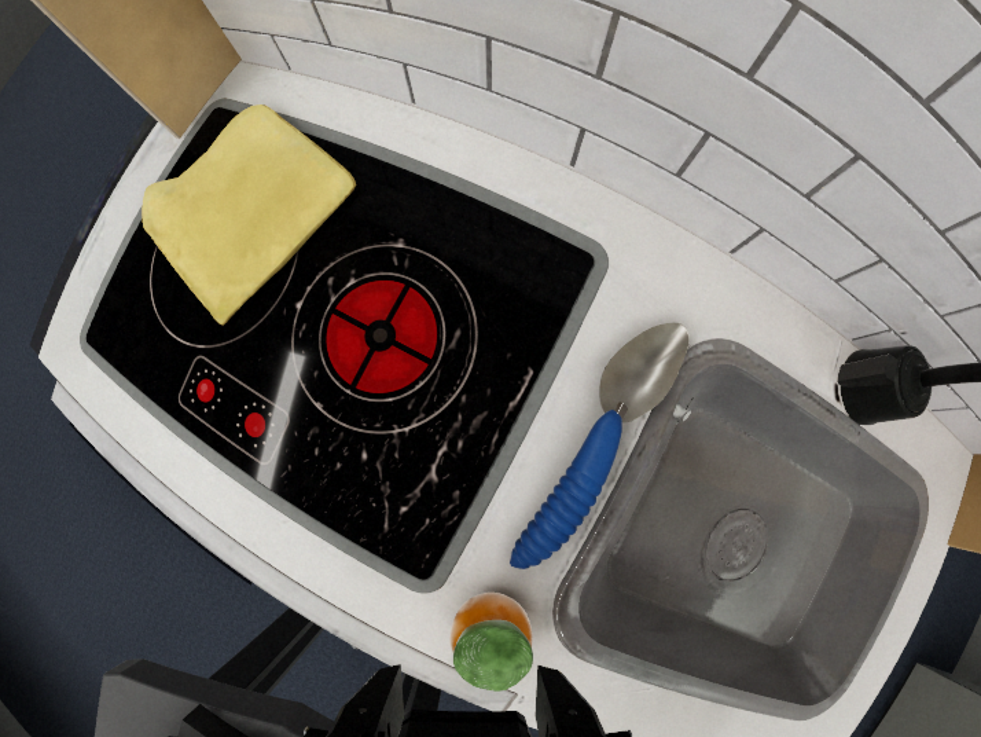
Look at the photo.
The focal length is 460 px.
Operator: how far ahead along the gripper direction is the yellow cloth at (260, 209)
Robot: Approx. 2.0 inches.
Operator: Lateral shift needed to align the end effector with the spoon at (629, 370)?
Robot: Right by 3.1 inches.
Operator: The gripper tips — how far from the spot at (168, 415)?
Robot: Approx. 8.5 inches.
Operator: Is the spot at (783, 432) right of the gripper or left of it?
Robot: Right.
Operator: How much space is there between your fingertips and the spot at (110, 297)?
Robot: Approx. 12.0 inches.
